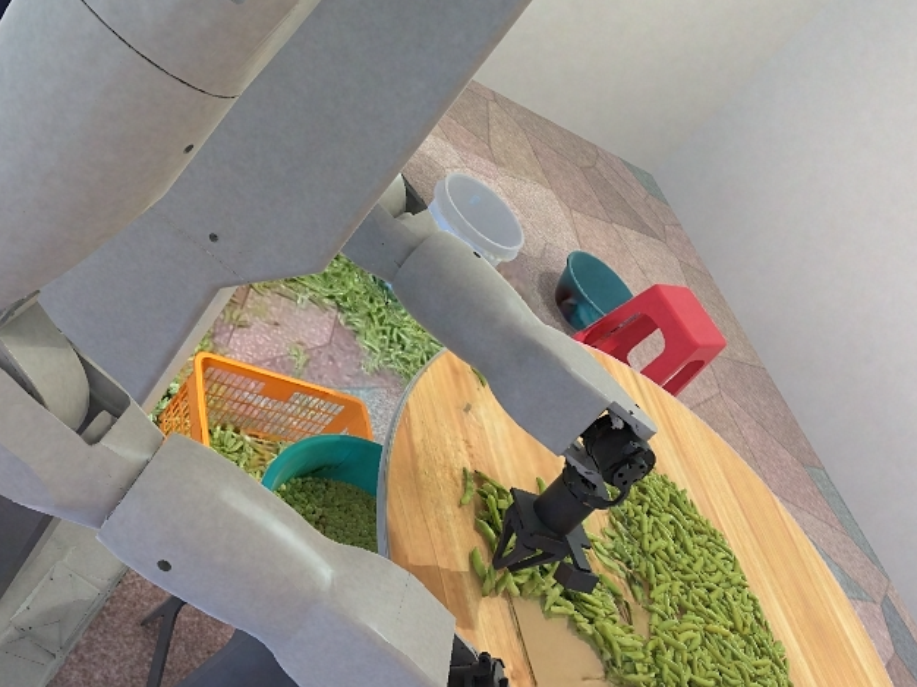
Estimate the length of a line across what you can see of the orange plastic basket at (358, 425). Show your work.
Physical size ≈ 40.4 cm
Opposite edges: (170, 400), (347, 394)
Apparent size = sqrt((347 - 170)^2 + (400 - 394)^2) = 177 px
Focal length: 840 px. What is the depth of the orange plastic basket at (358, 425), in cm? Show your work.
Depth = focal length * physical size / apparent size = 840 * 40.4 / 177 = 191.7 cm
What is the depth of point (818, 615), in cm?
157.5
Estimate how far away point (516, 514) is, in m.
1.000
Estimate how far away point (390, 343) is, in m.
2.520
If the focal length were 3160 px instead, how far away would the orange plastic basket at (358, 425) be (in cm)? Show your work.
Depth = focal length * physical size / apparent size = 3160 * 40.4 / 177 = 721.3 cm
